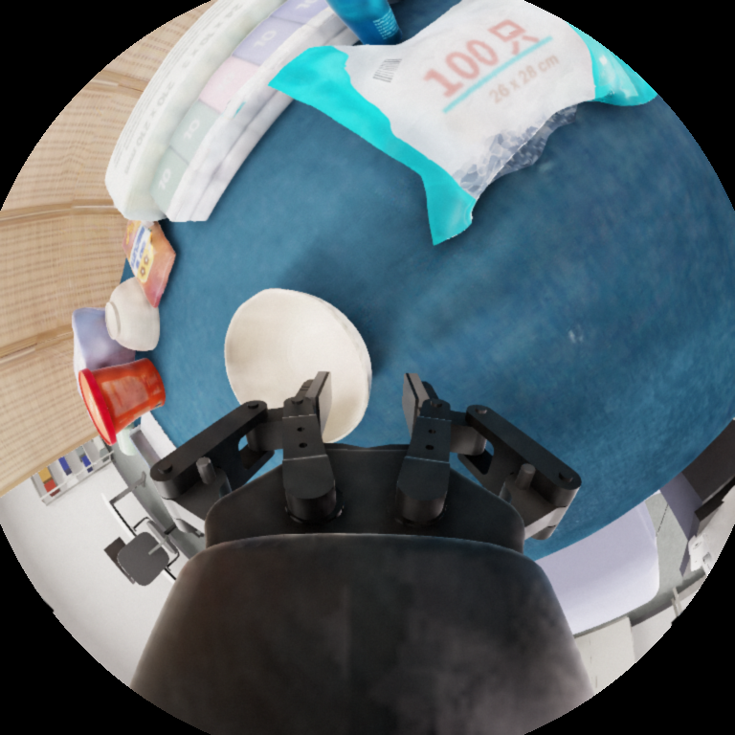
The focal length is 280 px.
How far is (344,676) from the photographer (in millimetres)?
11

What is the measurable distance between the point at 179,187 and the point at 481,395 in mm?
315

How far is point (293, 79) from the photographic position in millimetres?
103

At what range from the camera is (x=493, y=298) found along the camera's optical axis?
0.17 m

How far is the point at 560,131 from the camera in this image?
0.359 feet

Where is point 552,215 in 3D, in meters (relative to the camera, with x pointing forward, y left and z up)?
(0.137, -0.126, 0.103)

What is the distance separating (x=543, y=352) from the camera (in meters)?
0.17

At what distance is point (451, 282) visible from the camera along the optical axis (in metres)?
0.18

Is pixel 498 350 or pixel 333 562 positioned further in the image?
pixel 498 350

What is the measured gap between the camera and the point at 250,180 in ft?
0.65

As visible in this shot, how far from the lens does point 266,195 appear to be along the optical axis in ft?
0.65

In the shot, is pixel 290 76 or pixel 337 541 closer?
pixel 337 541

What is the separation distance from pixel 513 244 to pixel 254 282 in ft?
0.71

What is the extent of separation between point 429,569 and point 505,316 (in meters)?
0.18

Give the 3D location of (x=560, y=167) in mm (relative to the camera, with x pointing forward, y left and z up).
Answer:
(122, -134, 139)

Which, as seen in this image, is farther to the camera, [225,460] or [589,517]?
[589,517]

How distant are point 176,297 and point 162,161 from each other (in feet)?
0.54

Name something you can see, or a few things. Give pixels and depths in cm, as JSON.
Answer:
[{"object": "red noodle tub", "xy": [125, 385], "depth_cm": 27.8}, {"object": "white plastic package", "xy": [514, 95], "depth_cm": 8.9}, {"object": "snack bag", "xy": [149, 259], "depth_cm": 24.3}, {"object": "long white tissue pack", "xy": [141, 156], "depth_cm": 14.5}]
